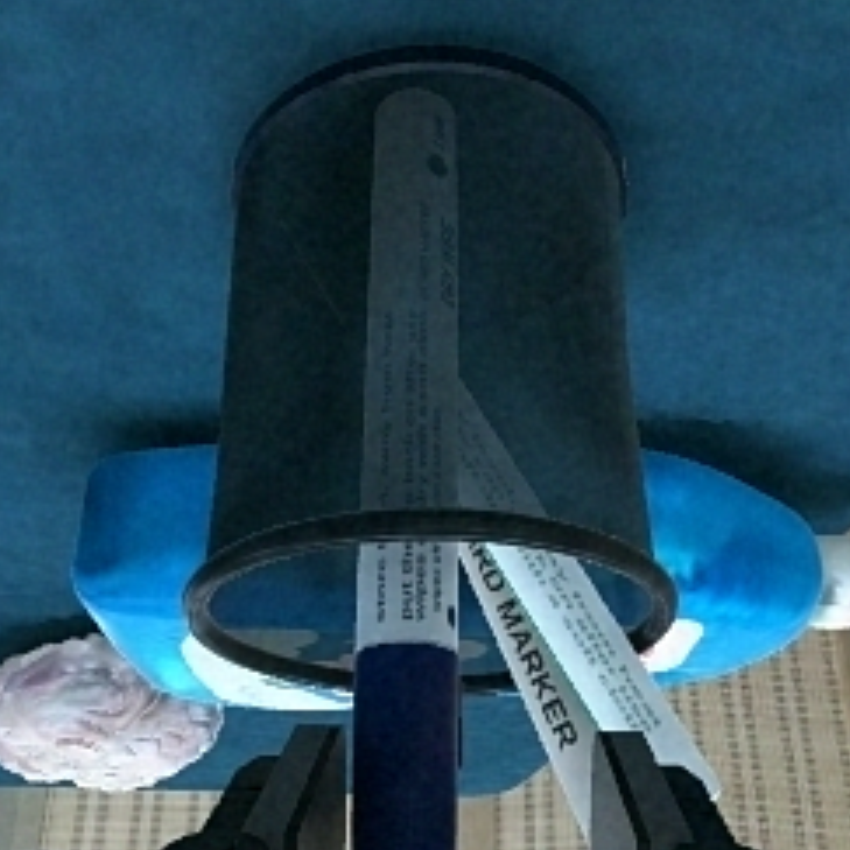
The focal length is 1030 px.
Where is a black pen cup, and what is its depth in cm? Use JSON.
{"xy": [344, 418], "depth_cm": 15.8}
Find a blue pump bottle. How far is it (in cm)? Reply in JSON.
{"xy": [725, 592], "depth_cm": 30.2}
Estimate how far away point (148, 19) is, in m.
0.182
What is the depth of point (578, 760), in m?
0.194
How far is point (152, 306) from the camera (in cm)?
25.9
